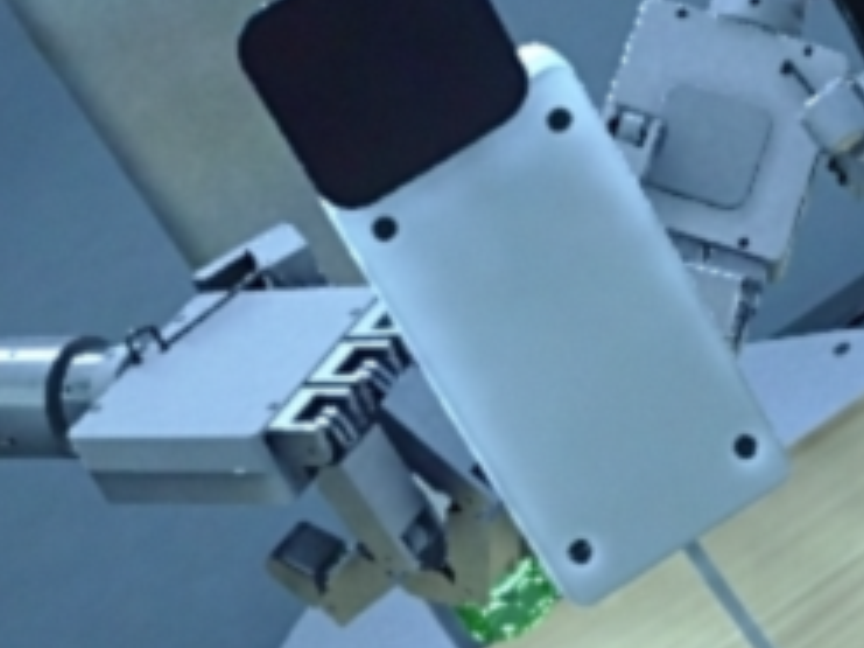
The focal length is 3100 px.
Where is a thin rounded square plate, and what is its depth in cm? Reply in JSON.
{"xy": [386, 89], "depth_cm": 95.5}
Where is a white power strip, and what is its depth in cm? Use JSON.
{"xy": [613, 467], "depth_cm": 104.0}
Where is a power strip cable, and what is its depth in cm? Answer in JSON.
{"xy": [715, 576], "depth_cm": 107.7}
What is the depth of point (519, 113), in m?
0.984
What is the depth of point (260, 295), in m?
1.246
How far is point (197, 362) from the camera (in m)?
1.217
